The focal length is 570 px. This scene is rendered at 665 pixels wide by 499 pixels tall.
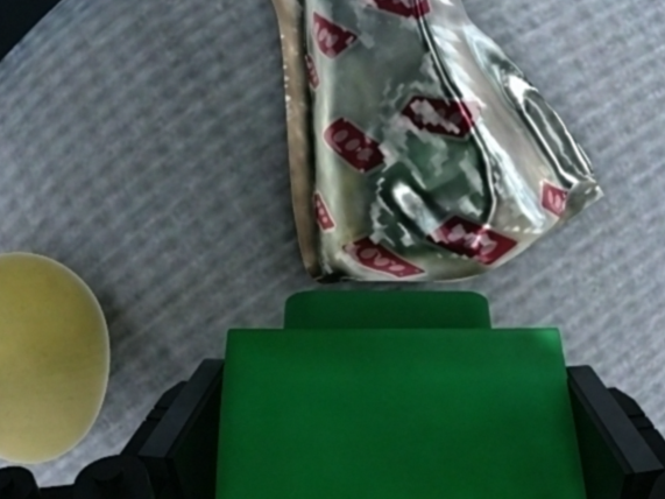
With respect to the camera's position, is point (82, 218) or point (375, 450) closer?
point (375, 450)

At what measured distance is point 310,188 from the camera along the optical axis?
7.76 inches

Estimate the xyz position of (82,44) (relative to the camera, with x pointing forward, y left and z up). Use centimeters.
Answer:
(20.7, 10.2, 8.2)

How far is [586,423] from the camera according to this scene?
0.09 metres

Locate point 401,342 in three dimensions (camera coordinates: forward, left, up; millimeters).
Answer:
(103, -12, -17)

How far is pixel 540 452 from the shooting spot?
0.09 m

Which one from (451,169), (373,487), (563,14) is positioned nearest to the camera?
(373,487)

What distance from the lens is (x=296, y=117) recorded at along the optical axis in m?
0.20

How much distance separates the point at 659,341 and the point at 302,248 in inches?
5.93

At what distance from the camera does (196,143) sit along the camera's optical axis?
8.22 inches

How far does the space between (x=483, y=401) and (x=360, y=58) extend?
11.2 cm

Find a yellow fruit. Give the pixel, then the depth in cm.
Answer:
(1,337), 15.2 cm

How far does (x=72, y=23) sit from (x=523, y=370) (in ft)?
0.69

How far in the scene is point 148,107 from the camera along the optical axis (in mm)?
208

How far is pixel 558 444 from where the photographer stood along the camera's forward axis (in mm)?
90

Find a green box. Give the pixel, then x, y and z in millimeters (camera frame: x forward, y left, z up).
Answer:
(337, 388), at (98, -1, -24)

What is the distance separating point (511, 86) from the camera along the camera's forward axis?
18.1 centimetres

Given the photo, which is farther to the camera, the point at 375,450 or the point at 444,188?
the point at 444,188

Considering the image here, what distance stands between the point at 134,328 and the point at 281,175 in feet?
0.27
